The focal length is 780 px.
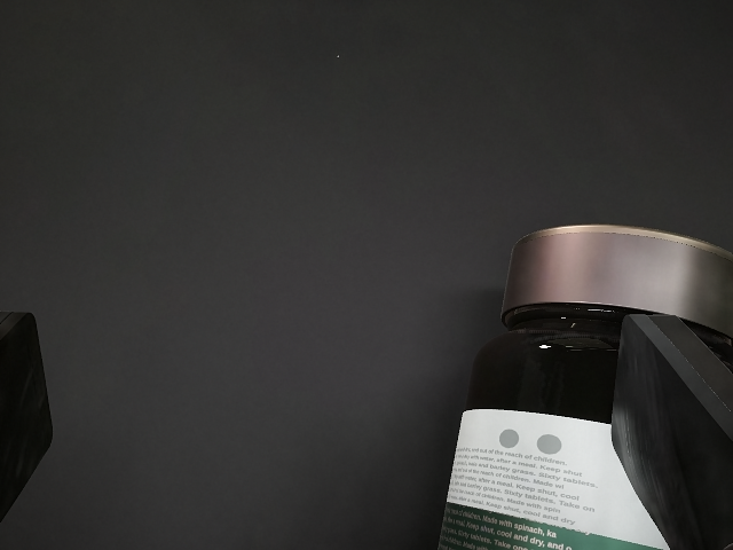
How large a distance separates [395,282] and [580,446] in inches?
3.38

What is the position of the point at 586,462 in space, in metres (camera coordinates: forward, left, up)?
(0.145, -0.041, -0.035)

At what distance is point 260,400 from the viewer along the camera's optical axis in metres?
0.213

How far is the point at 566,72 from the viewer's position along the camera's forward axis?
237 mm

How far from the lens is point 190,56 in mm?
242

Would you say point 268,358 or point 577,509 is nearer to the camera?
point 577,509

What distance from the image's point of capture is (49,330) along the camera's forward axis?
220 millimetres

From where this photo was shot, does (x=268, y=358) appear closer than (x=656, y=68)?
Yes

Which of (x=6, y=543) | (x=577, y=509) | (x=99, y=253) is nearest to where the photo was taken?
(x=577, y=509)

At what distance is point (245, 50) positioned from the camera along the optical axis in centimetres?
24.2

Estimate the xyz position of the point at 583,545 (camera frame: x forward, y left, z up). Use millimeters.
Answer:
(141, -39, -49)

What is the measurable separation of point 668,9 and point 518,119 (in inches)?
2.40

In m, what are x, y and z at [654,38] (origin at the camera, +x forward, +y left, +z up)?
(0.239, -0.089, 0.073)

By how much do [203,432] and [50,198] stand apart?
8.4cm

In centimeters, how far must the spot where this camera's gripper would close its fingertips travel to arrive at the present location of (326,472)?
9.0

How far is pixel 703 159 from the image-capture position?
0.228 metres

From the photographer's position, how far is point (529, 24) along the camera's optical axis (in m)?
0.242

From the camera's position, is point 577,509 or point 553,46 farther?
point 553,46

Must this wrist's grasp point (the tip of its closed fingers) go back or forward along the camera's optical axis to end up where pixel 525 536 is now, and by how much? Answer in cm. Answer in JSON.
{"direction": "forward", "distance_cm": 1.8}

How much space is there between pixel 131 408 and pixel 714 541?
0.540 feet

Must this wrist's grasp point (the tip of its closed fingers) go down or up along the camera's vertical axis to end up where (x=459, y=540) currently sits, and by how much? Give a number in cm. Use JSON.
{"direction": "down", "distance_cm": 4.3}

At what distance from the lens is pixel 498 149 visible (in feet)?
0.757

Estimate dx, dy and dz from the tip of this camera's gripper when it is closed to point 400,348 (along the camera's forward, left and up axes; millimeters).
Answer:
(88, -15, -10)

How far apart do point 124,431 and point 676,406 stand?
0.159m

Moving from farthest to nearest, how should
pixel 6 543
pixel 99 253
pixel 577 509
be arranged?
pixel 99 253, pixel 6 543, pixel 577 509

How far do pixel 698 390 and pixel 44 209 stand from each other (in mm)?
197

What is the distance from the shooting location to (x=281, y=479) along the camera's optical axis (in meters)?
0.207
